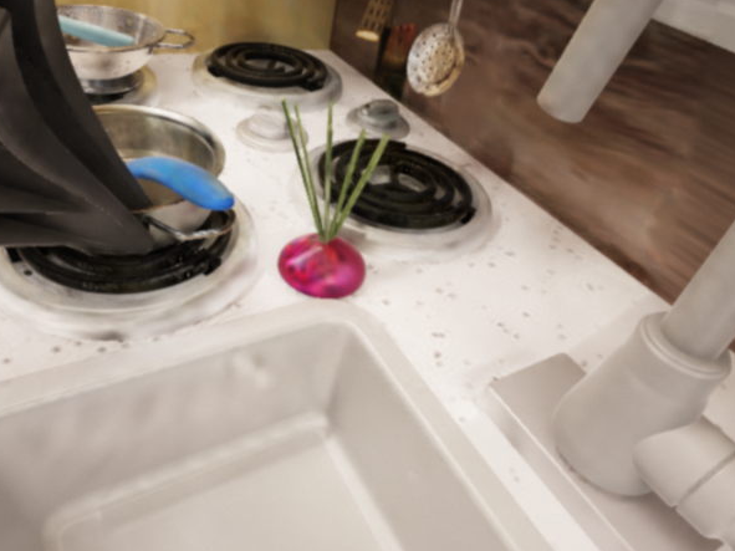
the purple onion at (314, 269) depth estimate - 26.9 cm
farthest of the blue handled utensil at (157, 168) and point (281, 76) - point (281, 76)
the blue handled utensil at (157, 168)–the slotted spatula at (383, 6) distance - 26.2 cm
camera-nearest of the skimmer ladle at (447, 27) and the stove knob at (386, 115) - the skimmer ladle
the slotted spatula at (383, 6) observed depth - 41.2 cm
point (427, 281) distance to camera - 30.1 cm
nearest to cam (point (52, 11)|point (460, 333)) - point (52, 11)
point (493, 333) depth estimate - 27.8 cm
